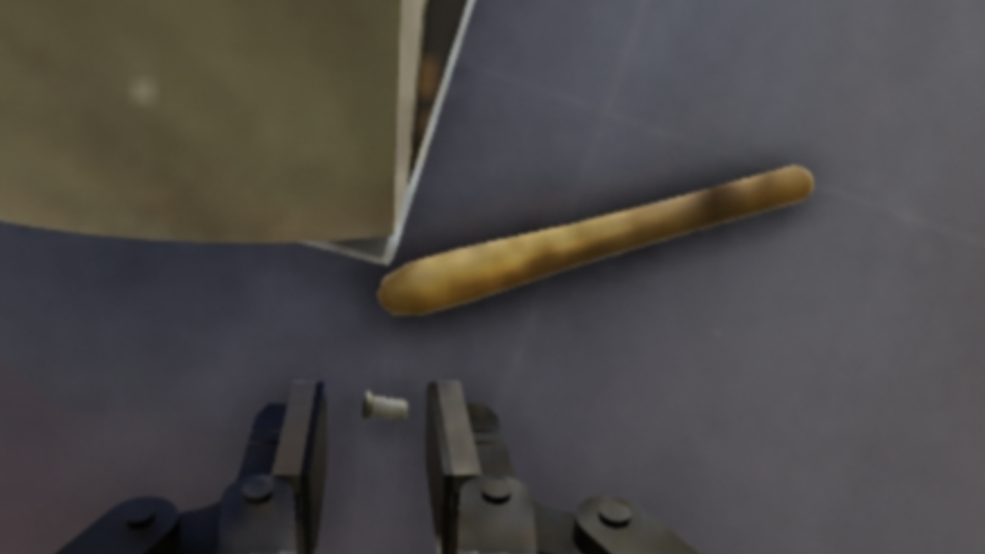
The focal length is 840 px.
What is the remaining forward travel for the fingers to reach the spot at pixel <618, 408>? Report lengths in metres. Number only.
0.027
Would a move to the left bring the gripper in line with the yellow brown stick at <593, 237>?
No
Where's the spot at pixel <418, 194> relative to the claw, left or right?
right
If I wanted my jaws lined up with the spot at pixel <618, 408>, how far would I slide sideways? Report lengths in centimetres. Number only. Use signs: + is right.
+6.0
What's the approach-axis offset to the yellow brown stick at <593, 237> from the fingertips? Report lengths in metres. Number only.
0.042
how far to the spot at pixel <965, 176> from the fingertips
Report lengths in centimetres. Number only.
16.7
